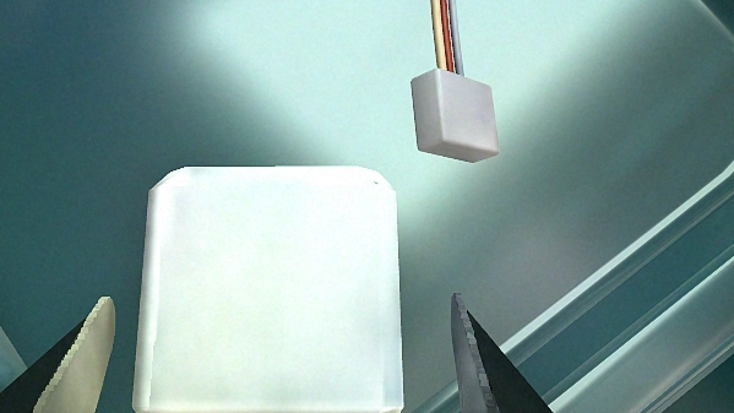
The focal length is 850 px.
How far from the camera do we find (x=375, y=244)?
97mm

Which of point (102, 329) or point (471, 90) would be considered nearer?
point (471, 90)

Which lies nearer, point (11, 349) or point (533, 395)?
point (533, 395)

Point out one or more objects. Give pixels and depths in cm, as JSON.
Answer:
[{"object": "white connector", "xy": [284, 300], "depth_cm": 9.5}]

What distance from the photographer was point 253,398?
0.304ft

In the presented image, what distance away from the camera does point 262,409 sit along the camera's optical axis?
9.3 cm

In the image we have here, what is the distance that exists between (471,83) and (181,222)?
0.041 metres

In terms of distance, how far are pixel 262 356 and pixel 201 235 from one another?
0.015 metres

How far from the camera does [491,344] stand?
0.085m

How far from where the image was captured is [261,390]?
0.305 feet

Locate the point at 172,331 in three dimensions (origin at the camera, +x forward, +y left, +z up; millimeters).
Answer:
(94, 22, -14)

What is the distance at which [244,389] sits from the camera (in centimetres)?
9.3

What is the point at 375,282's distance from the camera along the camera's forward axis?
96 millimetres

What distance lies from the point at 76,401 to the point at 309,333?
2.5 cm

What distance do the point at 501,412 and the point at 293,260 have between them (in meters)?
0.032

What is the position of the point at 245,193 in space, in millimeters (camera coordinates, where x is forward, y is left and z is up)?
(98, 14, 2)

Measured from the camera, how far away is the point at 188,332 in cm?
9.4
